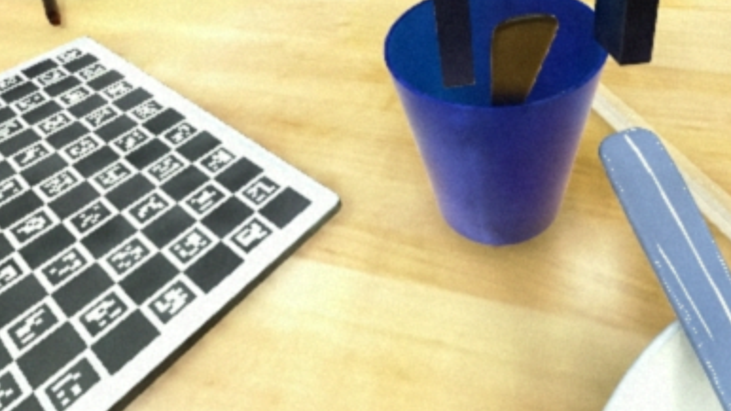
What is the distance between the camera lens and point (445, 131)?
15.1 cm

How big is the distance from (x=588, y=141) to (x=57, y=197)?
28.8 centimetres

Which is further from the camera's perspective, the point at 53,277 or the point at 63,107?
the point at 63,107

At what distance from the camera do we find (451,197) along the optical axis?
19.0 cm

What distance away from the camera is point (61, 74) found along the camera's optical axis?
14.97 inches

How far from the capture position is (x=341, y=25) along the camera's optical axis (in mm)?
366

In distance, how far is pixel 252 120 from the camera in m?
0.312

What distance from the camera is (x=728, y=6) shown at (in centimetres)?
27.8

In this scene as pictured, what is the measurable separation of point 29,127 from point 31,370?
0.179 m

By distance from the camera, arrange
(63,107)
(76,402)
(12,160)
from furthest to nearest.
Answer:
(63,107)
(12,160)
(76,402)

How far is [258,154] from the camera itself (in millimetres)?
280

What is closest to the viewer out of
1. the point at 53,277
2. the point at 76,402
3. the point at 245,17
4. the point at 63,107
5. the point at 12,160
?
the point at 76,402

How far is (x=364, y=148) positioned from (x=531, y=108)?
15.0cm

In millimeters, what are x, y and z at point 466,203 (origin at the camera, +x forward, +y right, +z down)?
(186, 44, -2)

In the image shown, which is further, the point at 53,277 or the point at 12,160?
the point at 12,160

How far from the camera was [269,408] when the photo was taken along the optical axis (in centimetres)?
19.9

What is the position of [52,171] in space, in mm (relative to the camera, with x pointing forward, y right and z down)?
(309, -167, -25)

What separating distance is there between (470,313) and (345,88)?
0.180 meters

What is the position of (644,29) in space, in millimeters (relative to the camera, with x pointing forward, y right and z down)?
(86, 62, -39)

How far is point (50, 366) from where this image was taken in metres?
0.227

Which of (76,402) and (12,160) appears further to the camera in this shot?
(12,160)

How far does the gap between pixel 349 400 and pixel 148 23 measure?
372mm

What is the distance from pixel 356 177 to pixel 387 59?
108 millimetres
